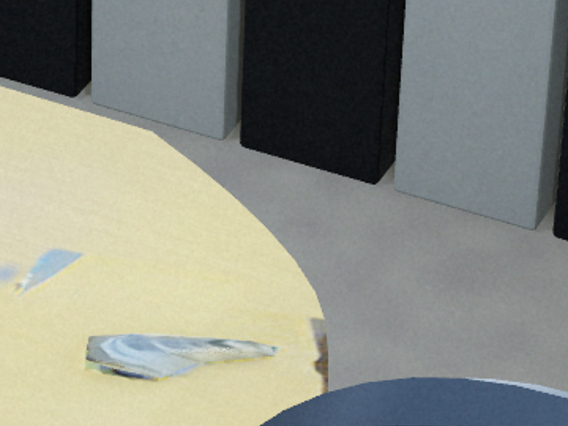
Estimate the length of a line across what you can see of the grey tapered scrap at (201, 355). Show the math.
Physical size ≈ 17.1 cm
Edge pixels: (85, 355), (276, 355)
Size in pixels = 276 - 85 = 191 px
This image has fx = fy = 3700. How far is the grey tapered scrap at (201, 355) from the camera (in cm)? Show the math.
Depth = focal length * physical size / size in pixels = 3700 * 17.1 / 191 = 331.3 cm
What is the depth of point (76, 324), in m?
3.305
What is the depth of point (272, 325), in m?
3.307
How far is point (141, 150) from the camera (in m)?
3.536
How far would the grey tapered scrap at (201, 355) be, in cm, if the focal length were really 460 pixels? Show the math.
Depth = focal length * physical size / size in pixels = 460 * 17.1 / 191 = 41.2 cm
